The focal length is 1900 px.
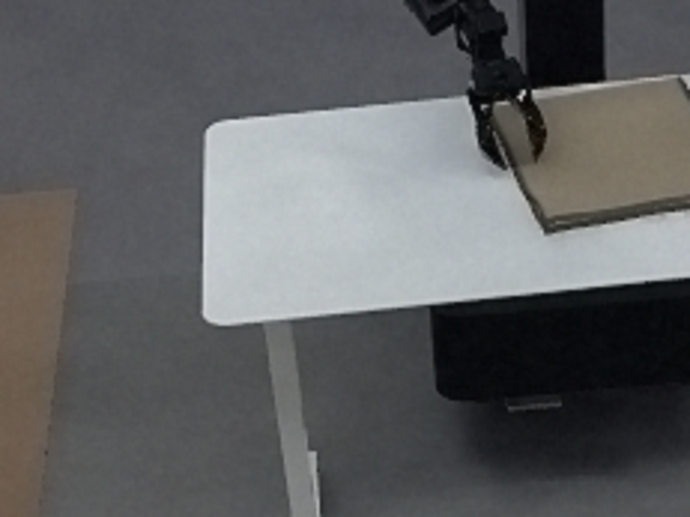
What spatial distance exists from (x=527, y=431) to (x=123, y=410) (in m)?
0.816

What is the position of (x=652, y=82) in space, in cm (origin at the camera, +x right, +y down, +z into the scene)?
(50.9, -29.2, 314.7)

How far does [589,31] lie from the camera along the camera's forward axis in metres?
3.561

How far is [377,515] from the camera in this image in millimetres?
3508

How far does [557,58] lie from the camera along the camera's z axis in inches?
141.35

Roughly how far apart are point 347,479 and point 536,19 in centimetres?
93.2

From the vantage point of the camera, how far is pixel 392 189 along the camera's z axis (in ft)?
9.676

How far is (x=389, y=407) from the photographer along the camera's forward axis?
3.773m

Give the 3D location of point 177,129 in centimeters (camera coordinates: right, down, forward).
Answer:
(-41.2, -31.6, 477.2)

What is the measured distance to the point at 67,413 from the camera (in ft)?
12.629

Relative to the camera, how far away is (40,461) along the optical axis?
12.213 ft

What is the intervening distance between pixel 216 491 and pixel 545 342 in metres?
0.687

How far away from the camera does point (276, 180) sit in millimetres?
3003
